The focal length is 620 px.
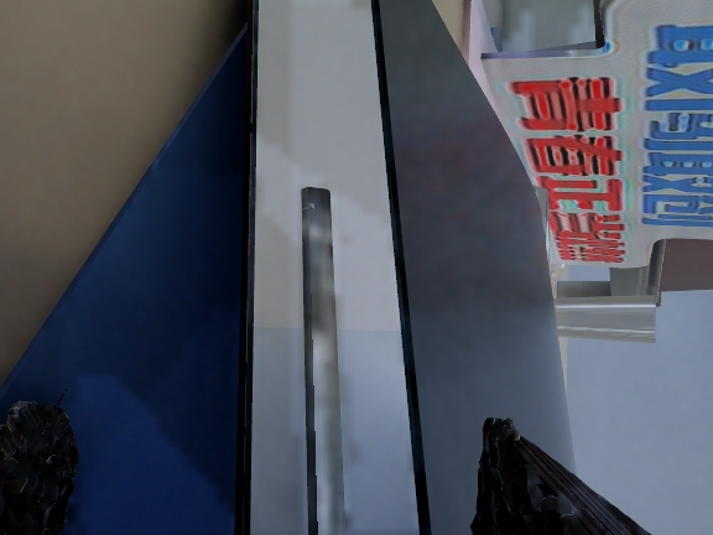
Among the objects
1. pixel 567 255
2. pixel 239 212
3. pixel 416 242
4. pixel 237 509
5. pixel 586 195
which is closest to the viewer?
pixel 237 509

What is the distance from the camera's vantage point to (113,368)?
114mm

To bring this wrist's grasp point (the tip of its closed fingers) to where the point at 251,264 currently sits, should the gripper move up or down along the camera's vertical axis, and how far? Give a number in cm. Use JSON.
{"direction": "up", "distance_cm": 2.9}

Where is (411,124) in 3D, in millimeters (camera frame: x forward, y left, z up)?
(151, -13, 34)

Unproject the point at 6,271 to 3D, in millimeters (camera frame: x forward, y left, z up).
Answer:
(97, 56, -1)

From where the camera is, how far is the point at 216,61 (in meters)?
0.151

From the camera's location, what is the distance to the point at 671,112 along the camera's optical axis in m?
0.444

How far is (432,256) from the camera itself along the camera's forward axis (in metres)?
0.141

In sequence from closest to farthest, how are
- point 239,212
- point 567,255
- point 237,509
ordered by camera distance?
point 237,509, point 239,212, point 567,255

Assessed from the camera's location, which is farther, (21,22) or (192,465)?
(192,465)

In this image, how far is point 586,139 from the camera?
0.497 metres

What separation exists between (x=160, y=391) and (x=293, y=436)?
0.131ft

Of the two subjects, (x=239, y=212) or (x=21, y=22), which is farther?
(x=239, y=212)

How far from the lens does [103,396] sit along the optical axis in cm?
11.2

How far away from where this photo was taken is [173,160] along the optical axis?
0.131 meters

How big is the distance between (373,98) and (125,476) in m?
0.090

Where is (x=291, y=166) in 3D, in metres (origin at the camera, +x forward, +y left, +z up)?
(0.121, 0.013, 0.020)

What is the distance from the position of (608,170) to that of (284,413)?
50.3 cm

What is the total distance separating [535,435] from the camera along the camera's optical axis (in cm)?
20.1

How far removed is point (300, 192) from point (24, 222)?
48 millimetres

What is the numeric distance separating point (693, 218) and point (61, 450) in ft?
2.052

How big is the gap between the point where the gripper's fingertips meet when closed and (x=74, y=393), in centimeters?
3.8

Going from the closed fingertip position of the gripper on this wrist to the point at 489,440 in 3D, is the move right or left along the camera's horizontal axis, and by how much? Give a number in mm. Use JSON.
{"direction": "right", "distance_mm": 32}

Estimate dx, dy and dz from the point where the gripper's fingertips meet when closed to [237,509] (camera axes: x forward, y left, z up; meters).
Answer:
(-0.003, 0.006, -0.009)

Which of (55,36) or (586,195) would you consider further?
(586,195)

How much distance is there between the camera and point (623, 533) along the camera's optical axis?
0.066 metres

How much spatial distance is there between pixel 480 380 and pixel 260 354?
0.235ft
